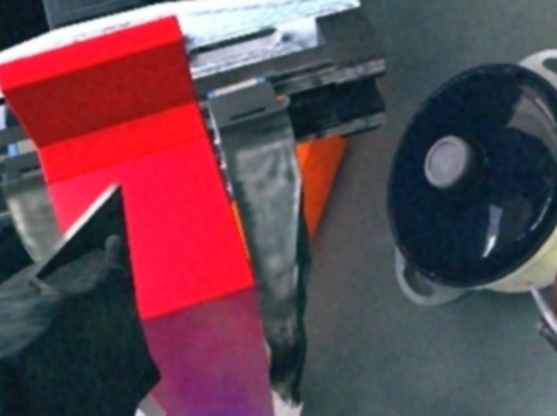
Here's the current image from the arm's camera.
The dark pot lid at pixel (x=499, y=124) is positioned to the gripper's right.
The surface at (x=151, y=71) is positioned to the gripper's left.
In the gripper frame, the vertical correction needed to align with the surface at (x=151, y=71) is 0.009 m up.
The lateral move that lines the hand up with the surface at (x=321, y=36) is 0.003 m left.
